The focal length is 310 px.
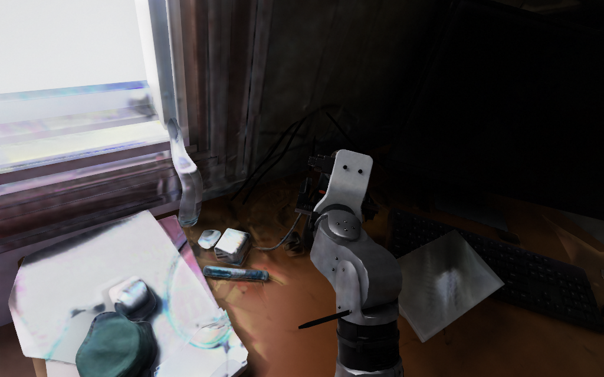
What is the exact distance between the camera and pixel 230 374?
0.40 m

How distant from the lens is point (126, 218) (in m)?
0.52

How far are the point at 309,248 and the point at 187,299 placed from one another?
0.23 meters

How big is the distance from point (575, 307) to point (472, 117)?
16.53 inches

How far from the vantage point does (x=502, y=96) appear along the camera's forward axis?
21.46 inches

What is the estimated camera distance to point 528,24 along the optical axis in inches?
19.09

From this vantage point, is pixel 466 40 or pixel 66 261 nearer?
pixel 66 261

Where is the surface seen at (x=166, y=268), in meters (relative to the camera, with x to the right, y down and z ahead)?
(-0.208, 0.124, 0.476)

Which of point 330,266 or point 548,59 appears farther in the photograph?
point 548,59

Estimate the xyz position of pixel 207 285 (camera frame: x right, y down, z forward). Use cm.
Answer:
(-14.4, 14.8, 47.3)

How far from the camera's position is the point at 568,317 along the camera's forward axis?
585 mm

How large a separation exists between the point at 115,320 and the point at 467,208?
29.71 inches

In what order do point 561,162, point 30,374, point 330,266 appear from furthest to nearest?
1. point 561,162
2. point 30,374
3. point 330,266

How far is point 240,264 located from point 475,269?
381 millimetres

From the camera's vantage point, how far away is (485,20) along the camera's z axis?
0.49 meters

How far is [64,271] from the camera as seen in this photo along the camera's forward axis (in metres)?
0.44

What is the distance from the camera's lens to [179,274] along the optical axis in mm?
474
